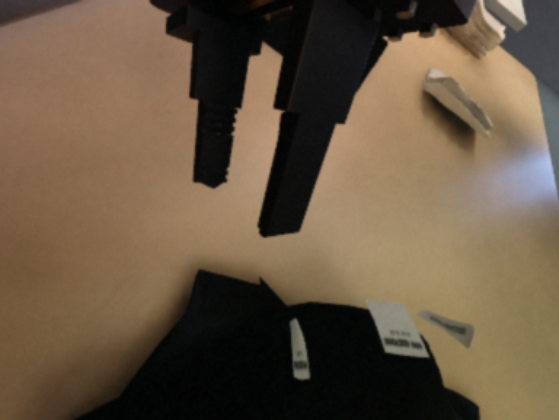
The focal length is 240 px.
the folded white towel located at (468, 107) distance from lens: 51 cm
depth reading for the surface at (344, 134): 40 cm
the surface at (54, 60) depth estimate: 24 cm
the surface at (489, 410) z-depth: 31 cm
camera distance the surface at (390, 86) minus the surface at (41, 29): 28 cm
